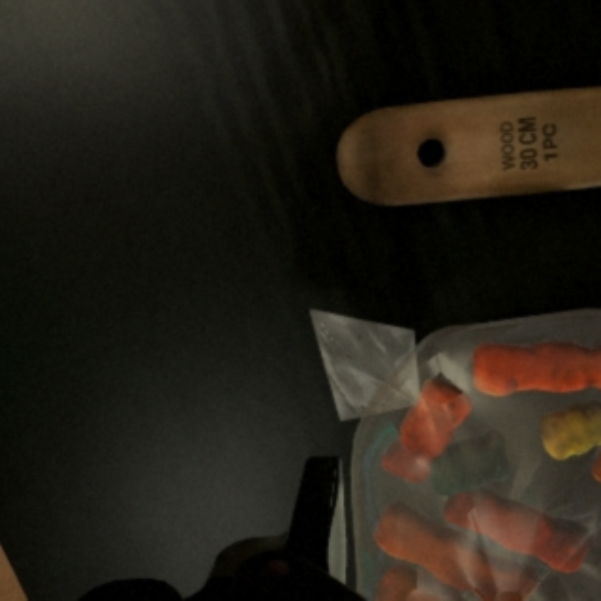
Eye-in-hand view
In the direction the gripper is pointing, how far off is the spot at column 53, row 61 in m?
0.026 m
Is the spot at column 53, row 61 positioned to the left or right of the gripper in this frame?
left
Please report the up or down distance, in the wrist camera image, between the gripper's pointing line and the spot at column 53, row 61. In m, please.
up 0.088 m
